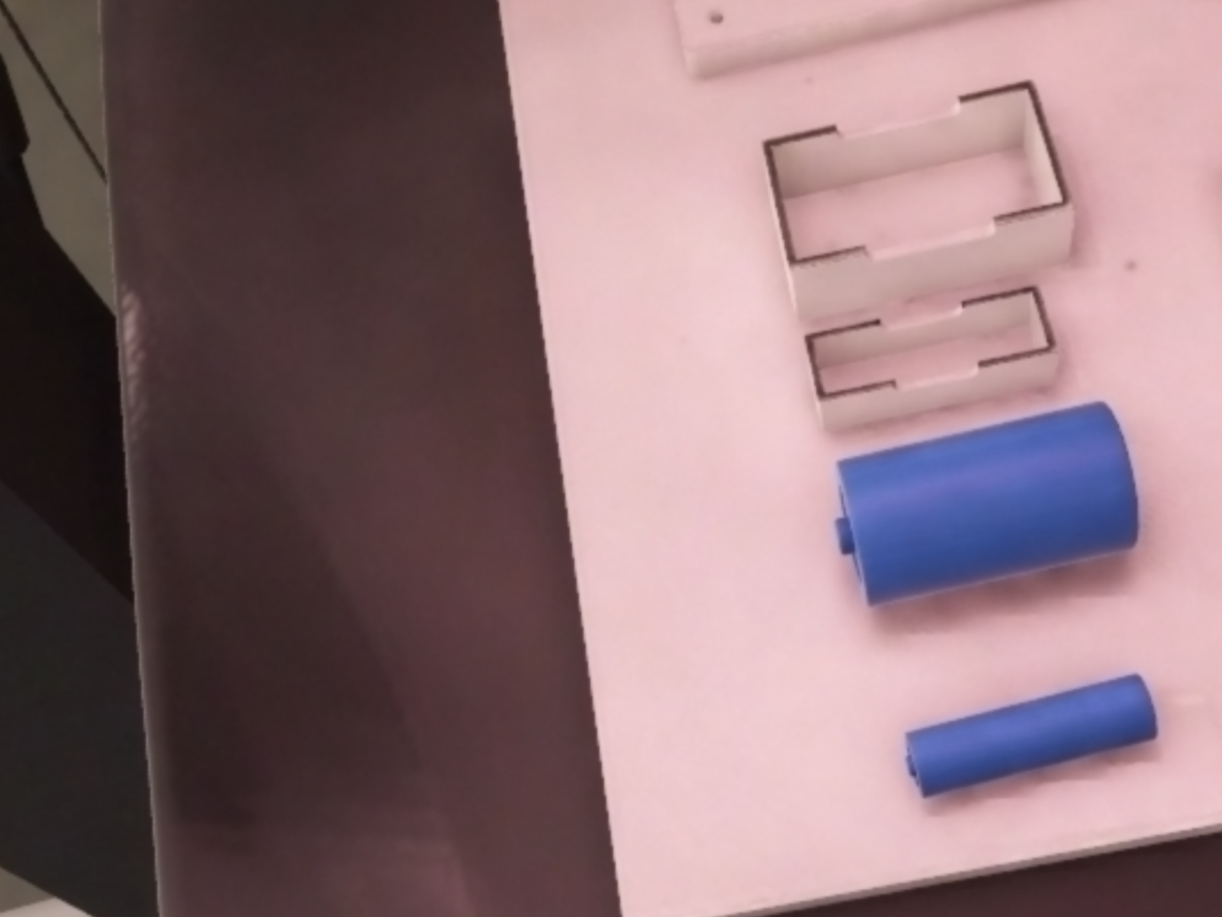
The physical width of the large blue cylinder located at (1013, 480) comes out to 0.032m.
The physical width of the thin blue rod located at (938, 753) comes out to 0.014m.
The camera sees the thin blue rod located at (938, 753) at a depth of 0.333m.
